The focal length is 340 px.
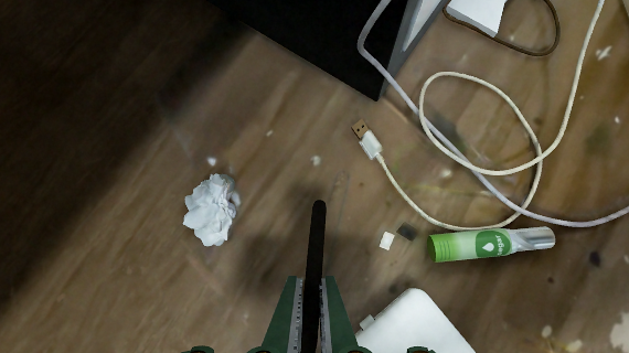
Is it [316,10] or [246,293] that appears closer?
[316,10]

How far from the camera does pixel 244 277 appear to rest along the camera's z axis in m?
0.250

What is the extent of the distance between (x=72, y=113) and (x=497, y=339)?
0.378m

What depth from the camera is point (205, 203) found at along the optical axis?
9.52 inches

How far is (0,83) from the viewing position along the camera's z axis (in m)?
0.297

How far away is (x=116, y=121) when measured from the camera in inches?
11.19

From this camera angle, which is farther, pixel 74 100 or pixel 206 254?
pixel 74 100

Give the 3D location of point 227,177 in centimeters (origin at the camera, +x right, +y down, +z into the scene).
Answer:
(-6.8, 0.1, 26.2)

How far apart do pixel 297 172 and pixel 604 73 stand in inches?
10.40

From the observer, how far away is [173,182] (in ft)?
0.885

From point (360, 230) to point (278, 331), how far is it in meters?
0.142

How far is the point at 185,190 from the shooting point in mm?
268

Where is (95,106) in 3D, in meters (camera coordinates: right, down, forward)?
(-0.188, -0.060, 0.288)

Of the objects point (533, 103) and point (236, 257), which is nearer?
point (236, 257)

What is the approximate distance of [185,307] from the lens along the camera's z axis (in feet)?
0.809

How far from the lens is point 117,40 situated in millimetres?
303

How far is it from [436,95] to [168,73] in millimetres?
229
